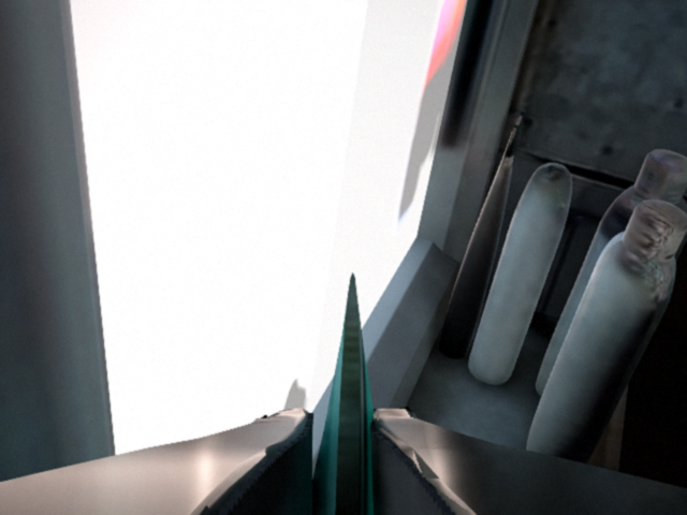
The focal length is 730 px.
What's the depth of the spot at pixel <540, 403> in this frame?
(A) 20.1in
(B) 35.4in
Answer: (A) 20.1in
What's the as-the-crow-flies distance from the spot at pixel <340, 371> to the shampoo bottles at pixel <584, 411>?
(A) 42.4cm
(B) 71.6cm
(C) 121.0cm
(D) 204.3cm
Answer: (A) 42.4cm
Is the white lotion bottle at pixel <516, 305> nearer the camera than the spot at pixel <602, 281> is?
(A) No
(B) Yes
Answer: (A) No
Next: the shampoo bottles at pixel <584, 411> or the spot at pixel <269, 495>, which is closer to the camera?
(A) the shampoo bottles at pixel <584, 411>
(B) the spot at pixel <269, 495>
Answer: (B) the spot at pixel <269, 495>
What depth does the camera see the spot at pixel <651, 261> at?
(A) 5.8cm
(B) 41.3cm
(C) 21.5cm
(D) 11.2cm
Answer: (B) 41.3cm
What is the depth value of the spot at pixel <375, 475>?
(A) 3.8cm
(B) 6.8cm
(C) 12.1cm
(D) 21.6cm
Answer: (B) 6.8cm
